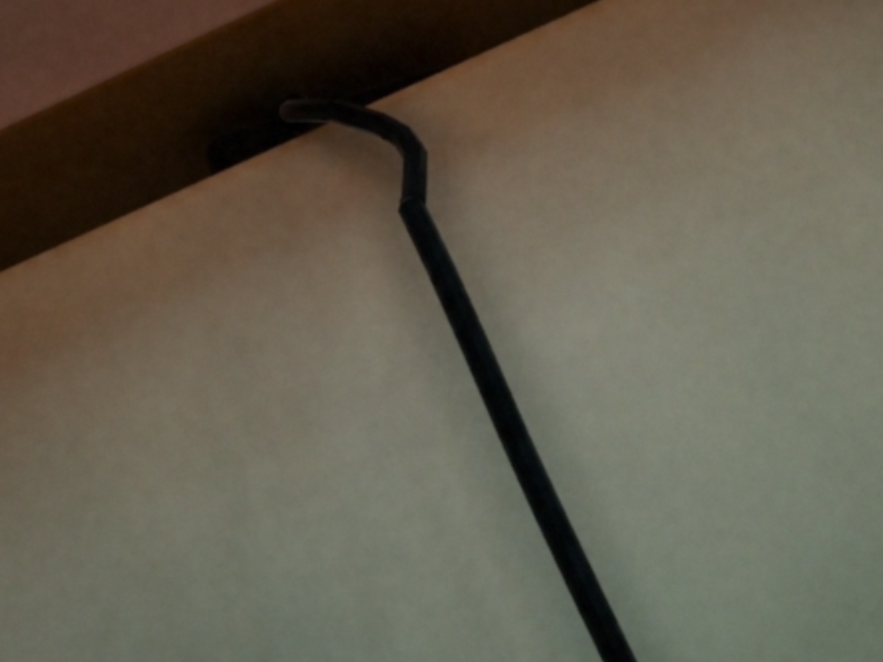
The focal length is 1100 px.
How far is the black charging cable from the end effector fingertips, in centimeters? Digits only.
2.8

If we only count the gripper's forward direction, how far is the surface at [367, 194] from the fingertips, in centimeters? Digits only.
6.5

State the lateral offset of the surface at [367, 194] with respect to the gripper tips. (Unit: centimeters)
left: 1.9

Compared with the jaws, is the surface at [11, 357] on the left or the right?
left

